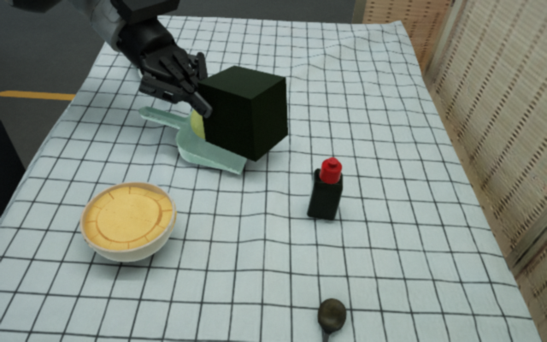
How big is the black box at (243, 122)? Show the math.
Actual size ~ 14.4 cm
Opposite edges: (241, 66), (245, 157)
Size in the image = sqrt((245 - 241)**2 + (157 - 66)**2) = 91 px
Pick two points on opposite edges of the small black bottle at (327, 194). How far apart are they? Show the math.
Actual size ~ 4.3 cm
Opposite edges: (310, 192), (340, 197)
Size in the image = sqrt((340 - 310)**2 + (197 - 192)**2) = 30 px
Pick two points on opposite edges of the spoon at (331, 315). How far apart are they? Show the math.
Actual size ~ 3.8 cm
Opposite edges: (327, 299), (336, 331)
Size in the image = sqrt((336 - 327)**2 + (331 - 299)**2) = 33 px
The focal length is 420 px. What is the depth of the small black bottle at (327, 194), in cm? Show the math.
Depth = focal length * actual size / size in the image = 420 * 4.3 / 30 = 60.2 cm
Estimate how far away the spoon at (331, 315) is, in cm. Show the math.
Depth = focal length * actual size / size in the image = 420 * 3.8 / 33 = 48.4 cm
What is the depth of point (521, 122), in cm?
84.3
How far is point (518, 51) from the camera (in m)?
0.827
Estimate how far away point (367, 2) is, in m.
1.379
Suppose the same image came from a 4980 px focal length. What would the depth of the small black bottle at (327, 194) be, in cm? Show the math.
Depth = focal length * actual size / size in the image = 4980 * 4.3 / 30 = 713.8 cm
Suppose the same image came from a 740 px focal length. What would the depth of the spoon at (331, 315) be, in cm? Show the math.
Depth = focal length * actual size / size in the image = 740 * 3.8 / 33 = 85.2 cm
